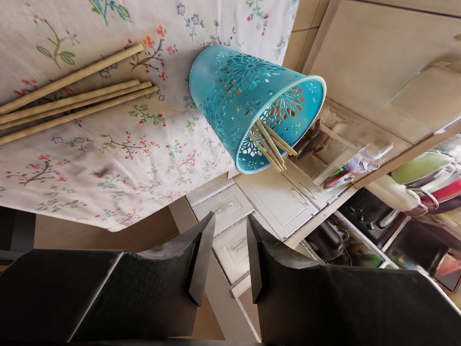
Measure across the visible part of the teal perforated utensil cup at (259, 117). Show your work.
Real size ≈ 17.9 cm
Edge pixels: (191, 95), (305, 132)
Size in the image = √((305 - 191)² + (132 - 95)²) = 120 px
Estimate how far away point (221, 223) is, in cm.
79.1
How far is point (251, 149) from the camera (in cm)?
23.5
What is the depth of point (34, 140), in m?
0.163
